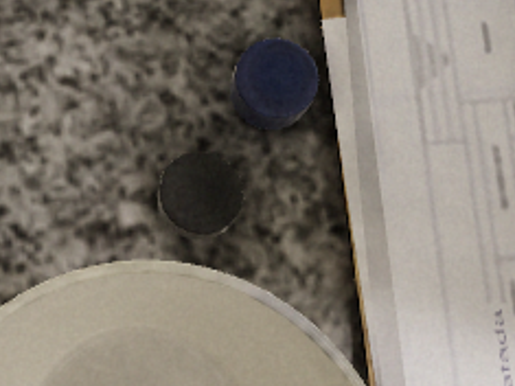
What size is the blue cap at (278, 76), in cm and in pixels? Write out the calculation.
Physical size ≈ 2.8 cm
Edges: (246, 120), (301, 46)
Size in pixels = sqrt((301 - 246)^2 + (120 - 46)^2) = 92 px
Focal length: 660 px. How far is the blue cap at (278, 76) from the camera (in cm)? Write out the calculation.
Depth = focal length * physical size / size in pixels = 660 * 2.8 / 92 = 20.1 cm
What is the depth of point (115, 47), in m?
0.214
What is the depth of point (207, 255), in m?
0.202
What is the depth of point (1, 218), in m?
0.201
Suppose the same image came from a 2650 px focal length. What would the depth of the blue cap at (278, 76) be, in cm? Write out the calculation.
Depth = focal length * physical size / size in pixels = 2650 * 2.8 / 92 = 80.7 cm
